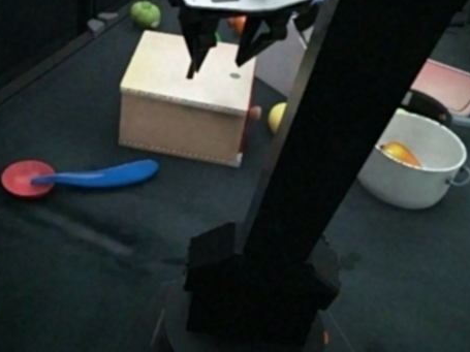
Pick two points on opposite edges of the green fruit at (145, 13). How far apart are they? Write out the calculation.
Real size ≈ 4.9 cm
Endpoints: (133, 5), (158, 23)
Size in the image = √((158 − 133)² + (23 − 5)²) = 31 px
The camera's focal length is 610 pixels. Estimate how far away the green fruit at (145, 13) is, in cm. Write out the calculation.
Distance = focal length × real size / size in the image = 610 × 4.9 / 31 = 96.4 cm
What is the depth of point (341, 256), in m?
0.624
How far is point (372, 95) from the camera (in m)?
0.246
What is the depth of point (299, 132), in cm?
27.1
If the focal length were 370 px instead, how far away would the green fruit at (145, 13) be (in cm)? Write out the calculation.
Distance = focal length × real size / size in the image = 370 × 4.9 / 31 = 58.5 cm
